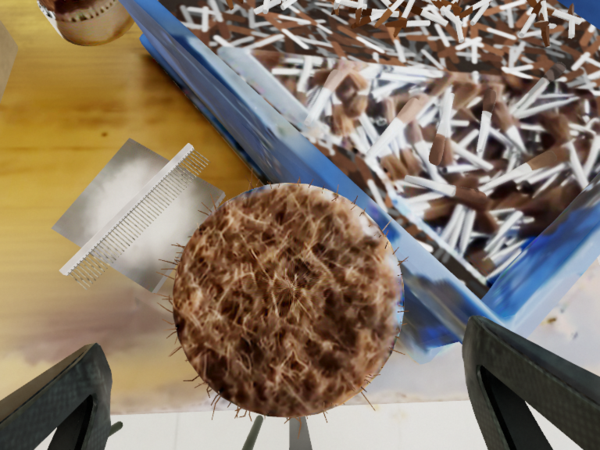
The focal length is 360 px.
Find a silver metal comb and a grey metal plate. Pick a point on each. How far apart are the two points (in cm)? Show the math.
Silver metal comb: at (124, 214), depth ~ 30.9 cm
Grey metal plate: at (158, 237), depth ~ 30.9 cm
Offset in the image plane ~ 3.4 cm
Depth offset = 30.9 - 30.9 = 0.0 cm
Distance = sqrt(offset in the image plane**2 + depth offset**2) = sqrt(3.4**2 + 0.0**2) = 3.4 cm
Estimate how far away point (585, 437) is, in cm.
6.0
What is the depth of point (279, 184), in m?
0.144
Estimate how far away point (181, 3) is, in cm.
25.7
